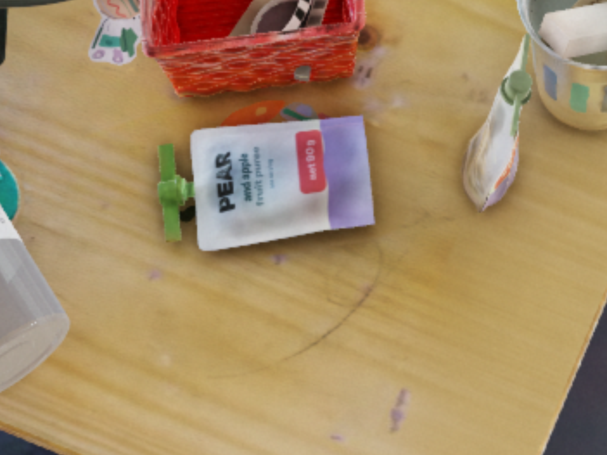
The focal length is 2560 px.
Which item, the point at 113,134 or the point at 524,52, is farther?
the point at 113,134

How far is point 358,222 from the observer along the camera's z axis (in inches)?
61.11

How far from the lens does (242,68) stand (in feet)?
5.154

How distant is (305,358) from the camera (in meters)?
1.541

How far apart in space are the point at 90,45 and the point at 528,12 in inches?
11.63

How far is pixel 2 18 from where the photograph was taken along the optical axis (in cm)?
151.2

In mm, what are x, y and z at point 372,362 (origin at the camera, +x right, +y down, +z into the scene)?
(42, 81, 1537)

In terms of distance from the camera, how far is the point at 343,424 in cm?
152.4

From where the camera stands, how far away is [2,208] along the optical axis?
1.589 meters

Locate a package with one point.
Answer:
[485, 189]

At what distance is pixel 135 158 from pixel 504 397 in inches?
10.86

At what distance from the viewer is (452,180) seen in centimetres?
157.8

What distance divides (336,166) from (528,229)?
0.123 meters

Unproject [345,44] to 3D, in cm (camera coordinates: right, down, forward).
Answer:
(2.5, -11.1, 155.4)

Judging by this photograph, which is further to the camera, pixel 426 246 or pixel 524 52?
pixel 426 246

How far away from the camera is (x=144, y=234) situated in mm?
1577

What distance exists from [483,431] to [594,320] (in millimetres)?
96
